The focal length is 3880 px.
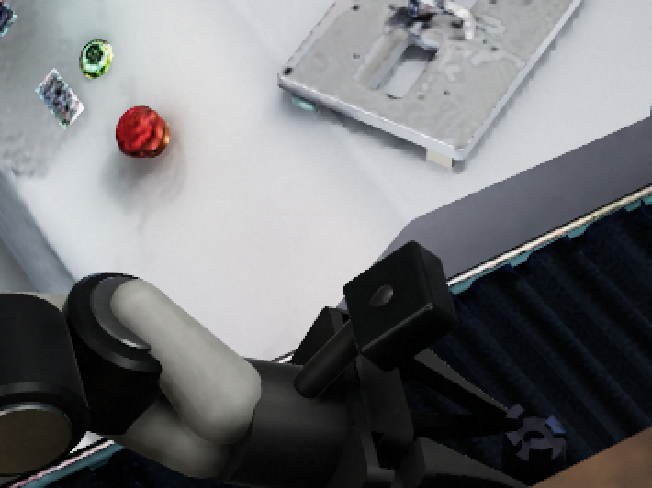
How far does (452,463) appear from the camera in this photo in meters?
1.720

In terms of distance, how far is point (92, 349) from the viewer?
5.517ft

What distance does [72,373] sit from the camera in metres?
1.660

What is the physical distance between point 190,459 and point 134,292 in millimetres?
81

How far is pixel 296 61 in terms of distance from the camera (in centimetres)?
196.9

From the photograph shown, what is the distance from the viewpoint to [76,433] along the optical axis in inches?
65.66

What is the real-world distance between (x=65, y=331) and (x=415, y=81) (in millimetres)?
343

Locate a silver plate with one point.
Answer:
[401,4]

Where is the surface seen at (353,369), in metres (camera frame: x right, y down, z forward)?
(0.012, 0.056, 1.728)

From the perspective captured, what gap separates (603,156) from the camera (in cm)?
197.2

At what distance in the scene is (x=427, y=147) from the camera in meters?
1.940

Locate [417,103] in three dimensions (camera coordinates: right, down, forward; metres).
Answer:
(0.046, -0.070, 1.949)

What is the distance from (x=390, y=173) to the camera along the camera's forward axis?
1.943 metres
